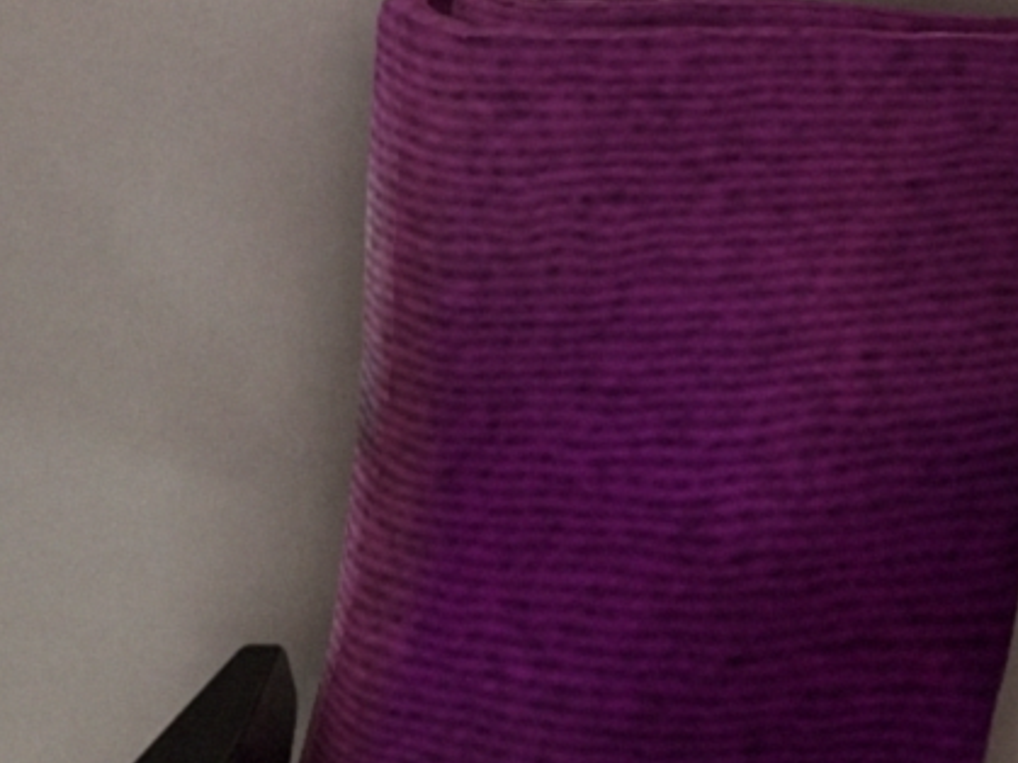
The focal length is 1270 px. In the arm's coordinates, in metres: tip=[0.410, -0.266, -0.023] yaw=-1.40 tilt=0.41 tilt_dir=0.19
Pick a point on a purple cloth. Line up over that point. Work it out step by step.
Purple cloth: pixel (623, 295)
Where the gripper would land: (689, 638)
Offset right in the picture ≈ -0.007 m
Offset up in the picture ≈ 0.042 m
Picture right, in the arm's axes = (cos(yaw), sin(yaw)) = (cos(-1.40), sin(-1.40)) = (0.170, -0.985)
Picture up, in the arm's axes = (-sin(yaw), cos(yaw)) = (0.985, 0.170)
Move = offset right × picture right + offset up × picture up = -0.007 × (0.170, -0.985) + 0.042 × (0.985, 0.170) = (0.040, 0.014) m
Target = tip + move = (0.410, -0.266) + (0.040, 0.014) = (0.450, -0.252) m
Length of the move = √(0.040² + 0.014²) = 0.042 m
Already lined up (within 0.02 m)? 0.042 ≥ 0.02, so no
